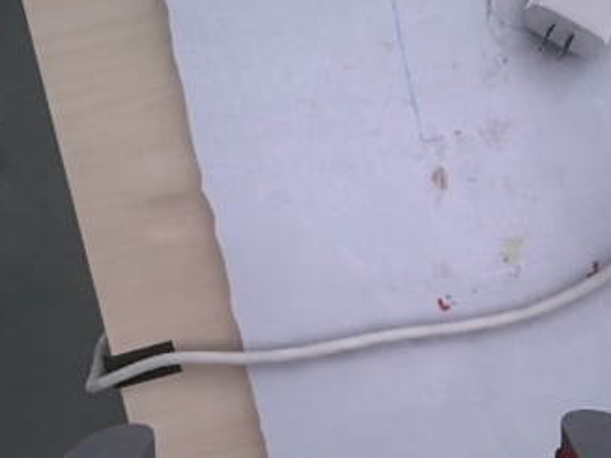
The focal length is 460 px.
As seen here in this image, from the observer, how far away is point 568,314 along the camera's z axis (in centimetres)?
26.7

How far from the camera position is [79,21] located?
11.95 inches

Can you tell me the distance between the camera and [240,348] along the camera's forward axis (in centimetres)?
30.5

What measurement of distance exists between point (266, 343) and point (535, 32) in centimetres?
25.1

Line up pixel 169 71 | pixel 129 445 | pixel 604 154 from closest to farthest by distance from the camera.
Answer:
1. pixel 129 445
2. pixel 604 154
3. pixel 169 71

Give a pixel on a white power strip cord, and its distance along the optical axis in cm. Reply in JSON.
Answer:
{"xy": [316, 350], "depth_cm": 27.4}

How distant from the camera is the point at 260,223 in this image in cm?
28.3

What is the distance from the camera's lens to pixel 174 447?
31.3 centimetres

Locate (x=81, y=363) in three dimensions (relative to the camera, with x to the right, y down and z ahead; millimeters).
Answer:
(-489, 300, 1097)

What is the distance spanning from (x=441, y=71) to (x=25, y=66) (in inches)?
42.56

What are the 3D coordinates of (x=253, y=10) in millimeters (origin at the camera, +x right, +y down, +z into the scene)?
(-29, -130, 277)

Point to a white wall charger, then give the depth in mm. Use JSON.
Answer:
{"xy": [591, 12], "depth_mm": 229}

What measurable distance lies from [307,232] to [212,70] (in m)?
0.112

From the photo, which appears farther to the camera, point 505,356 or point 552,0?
point 505,356

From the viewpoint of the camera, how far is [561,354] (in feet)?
0.883

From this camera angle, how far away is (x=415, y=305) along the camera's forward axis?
27.7 cm

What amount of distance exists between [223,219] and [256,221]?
0.020m

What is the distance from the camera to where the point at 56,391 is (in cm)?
110.6
